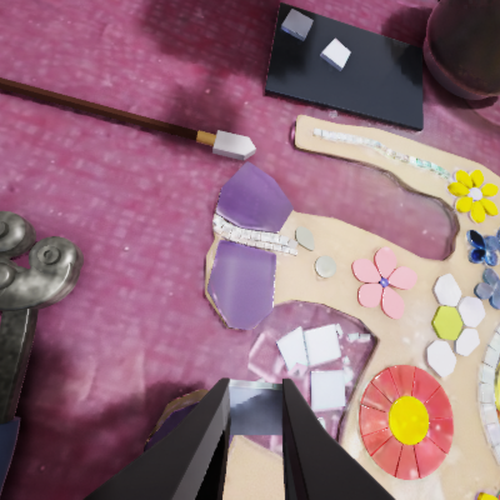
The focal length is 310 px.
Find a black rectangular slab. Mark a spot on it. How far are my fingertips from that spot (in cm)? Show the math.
Where the fingertips would meet: pixel (256, 393), depth ~ 10.3 cm
Black rectangular slab: pixel (380, 95), depth ~ 23.4 cm
Ahead = object depth - fingertip depth = 23.4 - 10.3 = 13.1 cm
Right of the fingertips ~ 8.6 cm
Down from the fingertips ~ -16.2 cm
Total distance = sqrt(ahead**2 + right**2 + down**2) = sqrt(13.1**2 + 8.6**2 + (-16.2)**2) = 22.5 cm
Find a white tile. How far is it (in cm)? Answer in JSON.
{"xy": [338, 58], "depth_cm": 22.9}
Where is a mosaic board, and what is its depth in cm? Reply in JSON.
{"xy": [423, 445], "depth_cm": 17.8}
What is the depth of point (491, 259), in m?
0.220
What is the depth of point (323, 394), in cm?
17.6
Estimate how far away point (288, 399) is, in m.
0.083
